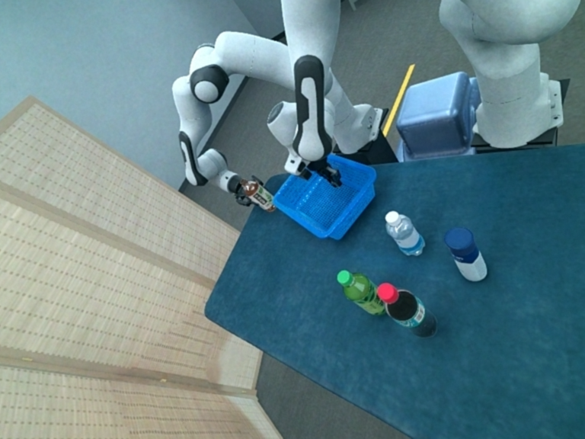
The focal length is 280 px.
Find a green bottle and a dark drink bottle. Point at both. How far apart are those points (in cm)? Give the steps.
Green bottle: at (359, 293), depth ≈ 62.0 cm
Dark drink bottle: at (420, 325), depth ≈ 55.6 cm
Gap in the image plane ≈ 11.4 cm
Depth gap = 62.0 − 55.6 = 6.4 cm
Distance = √(gap in the image plane² + depth gap²) = √(11.4² + 6.4²) = 13.1 cm
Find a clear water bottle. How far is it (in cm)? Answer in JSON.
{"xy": [414, 244], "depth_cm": 69.8}
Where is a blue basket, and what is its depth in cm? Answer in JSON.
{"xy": [365, 190], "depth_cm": 82.4}
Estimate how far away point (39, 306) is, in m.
1.036
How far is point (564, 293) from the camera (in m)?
0.531
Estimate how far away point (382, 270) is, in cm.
77.8
